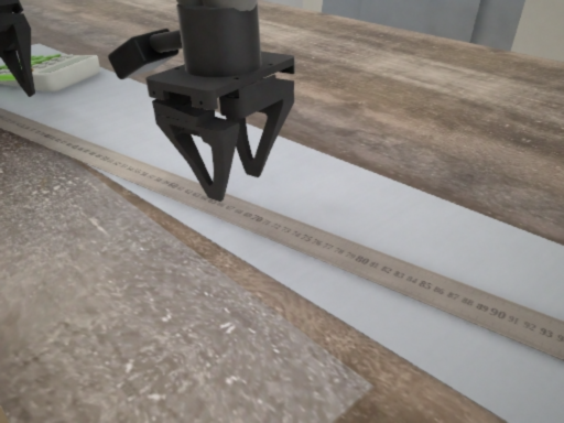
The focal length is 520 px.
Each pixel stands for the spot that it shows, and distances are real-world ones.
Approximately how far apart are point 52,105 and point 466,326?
583 mm

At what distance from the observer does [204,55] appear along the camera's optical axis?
35.6cm

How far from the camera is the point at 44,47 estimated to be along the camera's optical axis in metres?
0.919

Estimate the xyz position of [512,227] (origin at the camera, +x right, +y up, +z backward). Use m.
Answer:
(0.192, -0.013, -0.432)

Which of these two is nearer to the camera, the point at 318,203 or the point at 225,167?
the point at 225,167

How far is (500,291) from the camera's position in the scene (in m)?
0.364

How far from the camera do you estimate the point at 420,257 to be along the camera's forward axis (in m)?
0.398

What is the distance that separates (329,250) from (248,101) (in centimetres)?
12.9

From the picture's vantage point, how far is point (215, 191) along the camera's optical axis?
0.411 metres

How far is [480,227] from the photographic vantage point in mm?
432

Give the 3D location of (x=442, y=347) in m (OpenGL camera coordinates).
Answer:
(0.099, -0.084, -0.320)

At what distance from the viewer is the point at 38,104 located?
2.237 feet

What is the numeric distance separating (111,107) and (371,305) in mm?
469

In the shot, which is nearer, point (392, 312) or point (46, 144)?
point (392, 312)

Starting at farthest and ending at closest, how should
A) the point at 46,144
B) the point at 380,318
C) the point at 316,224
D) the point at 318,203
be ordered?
the point at 46,144
the point at 318,203
the point at 316,224
the point at 380,318

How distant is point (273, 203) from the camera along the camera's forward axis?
1.531 feet

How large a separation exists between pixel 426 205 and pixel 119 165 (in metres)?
0.303
